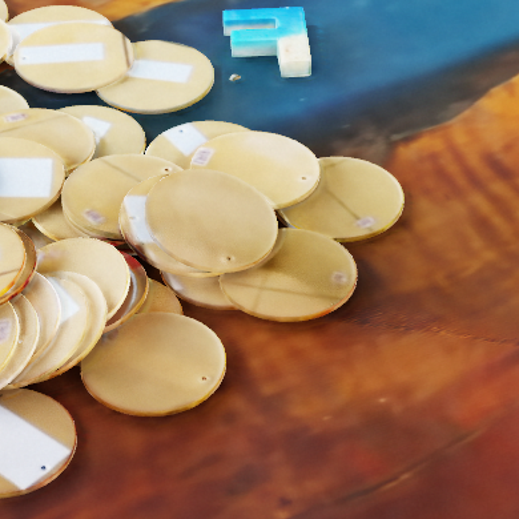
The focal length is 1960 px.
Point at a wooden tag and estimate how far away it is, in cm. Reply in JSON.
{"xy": [49, 64], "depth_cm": 82.5}
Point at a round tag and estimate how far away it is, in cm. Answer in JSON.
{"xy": [27, 427], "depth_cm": 66.7}
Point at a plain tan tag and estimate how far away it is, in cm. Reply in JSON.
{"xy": [169, 366], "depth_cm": 68.6}
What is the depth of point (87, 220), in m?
0.733
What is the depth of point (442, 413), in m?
0.674
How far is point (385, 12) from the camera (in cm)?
86.0
